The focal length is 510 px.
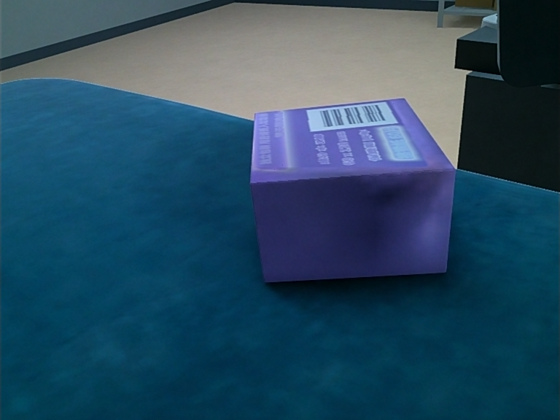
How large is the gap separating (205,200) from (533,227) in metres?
0.15

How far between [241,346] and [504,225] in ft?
0.40

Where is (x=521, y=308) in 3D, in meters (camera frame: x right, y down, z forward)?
(0.081, 0.033, 0.171)

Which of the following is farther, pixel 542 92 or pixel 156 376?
pixel 542 92

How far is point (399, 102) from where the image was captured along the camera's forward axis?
0.22 meters

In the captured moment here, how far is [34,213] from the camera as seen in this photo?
258mm

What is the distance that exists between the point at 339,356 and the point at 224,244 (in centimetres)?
7.8

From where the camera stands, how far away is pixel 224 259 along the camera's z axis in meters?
0.21

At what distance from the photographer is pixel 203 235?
8.92 inches

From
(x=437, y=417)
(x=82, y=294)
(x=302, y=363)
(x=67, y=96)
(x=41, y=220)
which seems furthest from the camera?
(x=67, y=96)

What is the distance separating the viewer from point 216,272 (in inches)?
7.99

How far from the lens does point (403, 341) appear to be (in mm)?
163

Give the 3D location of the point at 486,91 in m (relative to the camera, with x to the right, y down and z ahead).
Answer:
(0.153, -0.088, 0.378)

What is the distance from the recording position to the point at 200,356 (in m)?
0.17

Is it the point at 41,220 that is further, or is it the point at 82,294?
the point at 41,220

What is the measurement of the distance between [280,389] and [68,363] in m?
0.07

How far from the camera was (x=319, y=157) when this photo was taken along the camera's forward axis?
7.18 inches

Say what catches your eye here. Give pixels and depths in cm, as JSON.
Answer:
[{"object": "purple box", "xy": [326, 210], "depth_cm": 17.6}]
